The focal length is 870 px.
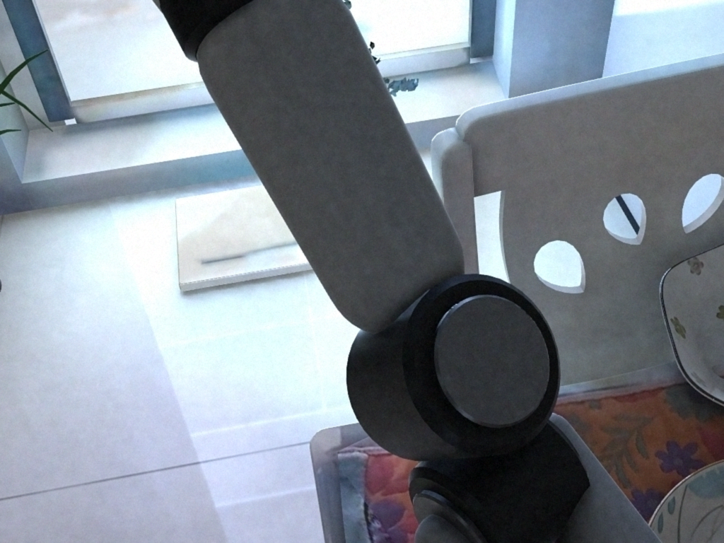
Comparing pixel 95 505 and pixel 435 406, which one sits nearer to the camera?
pixel 435 406

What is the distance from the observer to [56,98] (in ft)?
6.605

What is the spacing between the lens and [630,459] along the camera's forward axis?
604 mm

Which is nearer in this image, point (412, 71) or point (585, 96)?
point (585, 96)

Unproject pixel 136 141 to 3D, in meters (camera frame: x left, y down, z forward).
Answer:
(0.521, -0.301, 2.016)

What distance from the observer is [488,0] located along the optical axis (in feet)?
6.665

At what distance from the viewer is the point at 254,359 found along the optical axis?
165.2cm

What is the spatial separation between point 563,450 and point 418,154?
126 mm

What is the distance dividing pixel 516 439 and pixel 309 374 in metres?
1.334

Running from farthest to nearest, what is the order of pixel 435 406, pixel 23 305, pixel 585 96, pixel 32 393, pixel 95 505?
1. pixel 23 305
2. pixel 32 393
3. pixel 95 505
4. pixel 585 96
5. pixel 435 406

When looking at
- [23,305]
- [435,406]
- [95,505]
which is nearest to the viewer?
[435,406]

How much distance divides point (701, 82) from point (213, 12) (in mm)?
460

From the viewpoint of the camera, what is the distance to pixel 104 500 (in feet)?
4.795

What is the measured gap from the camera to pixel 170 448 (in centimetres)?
152.5

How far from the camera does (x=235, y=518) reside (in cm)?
142.5

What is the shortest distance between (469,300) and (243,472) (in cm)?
125.0

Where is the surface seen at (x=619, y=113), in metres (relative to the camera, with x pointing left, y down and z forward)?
(-0.190, -0.116, 0.644)

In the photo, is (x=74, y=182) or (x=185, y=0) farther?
(x=74, y=182)

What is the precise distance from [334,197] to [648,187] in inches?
18.02

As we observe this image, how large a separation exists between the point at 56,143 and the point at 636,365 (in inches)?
64.02

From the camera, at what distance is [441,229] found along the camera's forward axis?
1.024ft

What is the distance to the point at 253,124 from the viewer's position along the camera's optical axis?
0.310 meters

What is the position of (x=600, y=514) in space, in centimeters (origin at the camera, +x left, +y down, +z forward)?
(-9.1, 9.3, 33.5)
